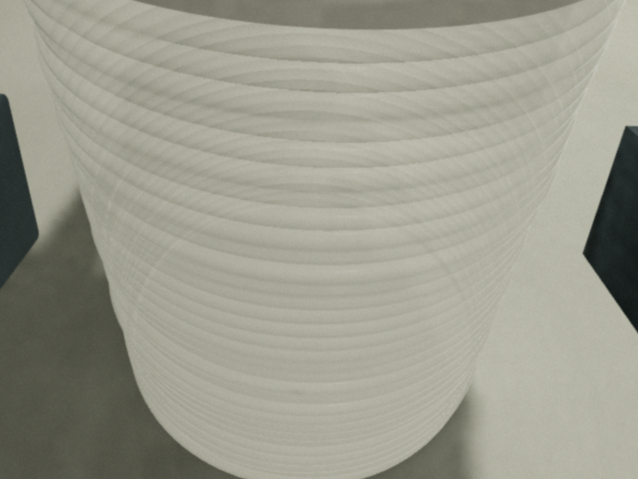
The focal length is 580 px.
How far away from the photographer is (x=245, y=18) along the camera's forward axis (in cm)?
5.9

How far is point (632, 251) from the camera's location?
0.238 feet

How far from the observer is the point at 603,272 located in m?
0.080

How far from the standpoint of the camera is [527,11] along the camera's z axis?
2.48 inches

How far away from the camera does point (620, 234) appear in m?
0.075

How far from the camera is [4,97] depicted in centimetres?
7.1

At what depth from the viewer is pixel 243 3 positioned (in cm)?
5.8

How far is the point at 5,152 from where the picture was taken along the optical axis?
0.237 ft
